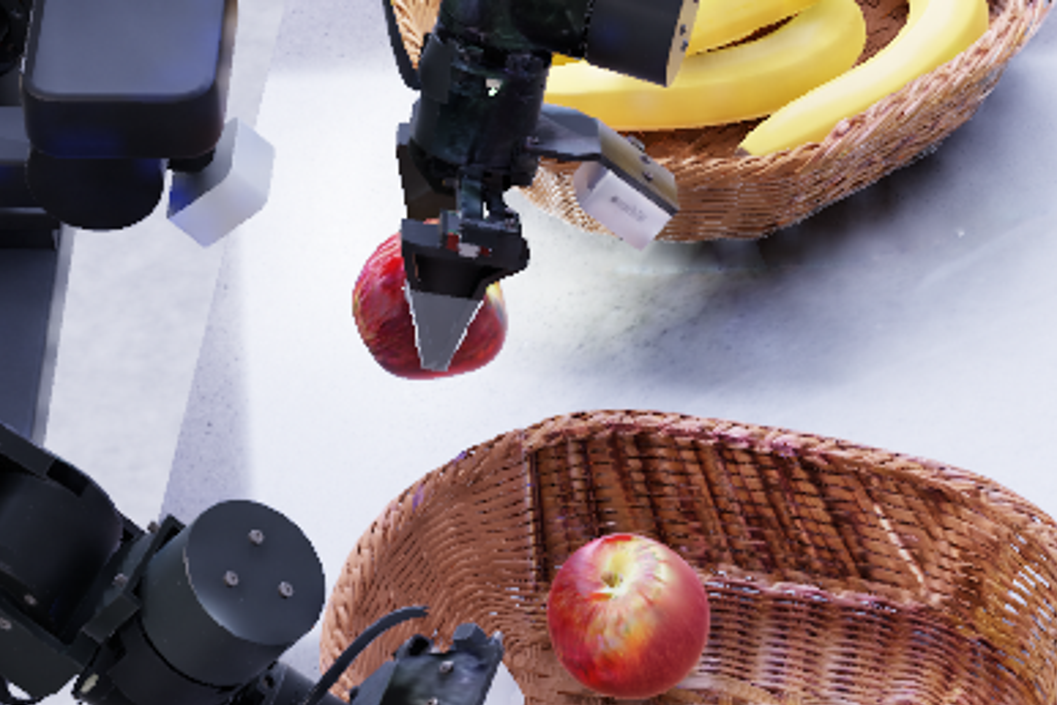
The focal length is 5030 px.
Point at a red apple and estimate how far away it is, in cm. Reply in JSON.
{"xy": [610, 594], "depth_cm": 233.8}
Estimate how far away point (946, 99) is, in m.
2.58
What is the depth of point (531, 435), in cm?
240.7
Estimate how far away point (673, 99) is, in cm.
261.8
